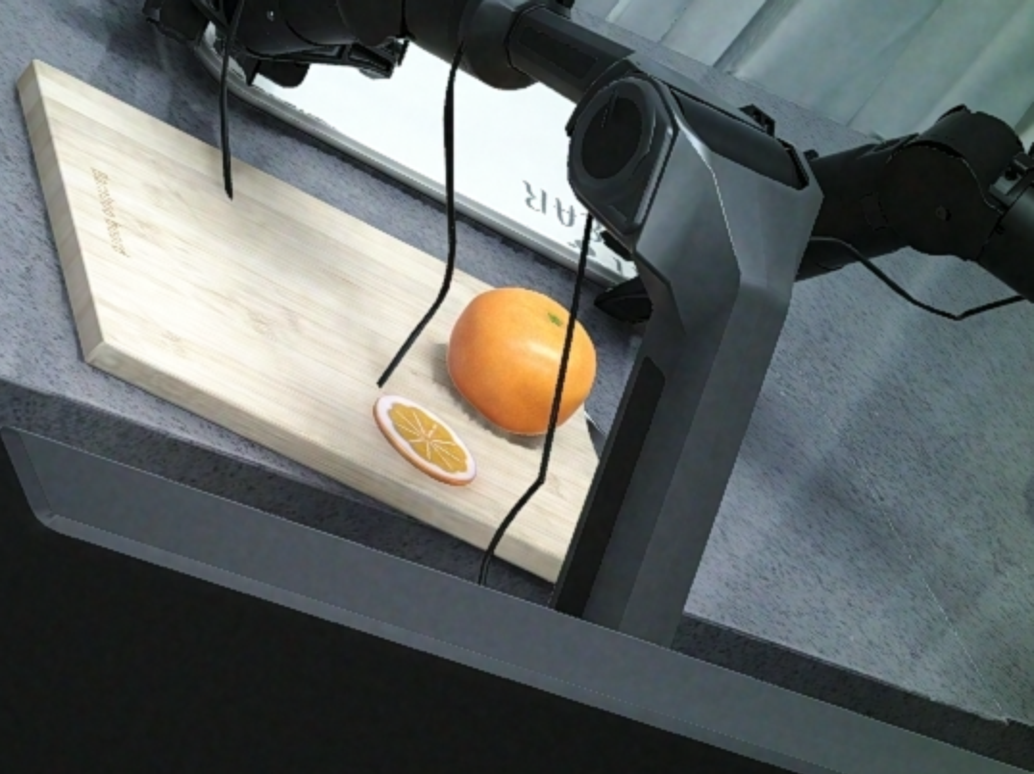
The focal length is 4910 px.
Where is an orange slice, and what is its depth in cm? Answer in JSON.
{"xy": [412, 429], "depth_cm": 228.6}
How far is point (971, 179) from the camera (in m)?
2.418
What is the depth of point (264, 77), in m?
2.544
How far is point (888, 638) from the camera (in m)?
2.498
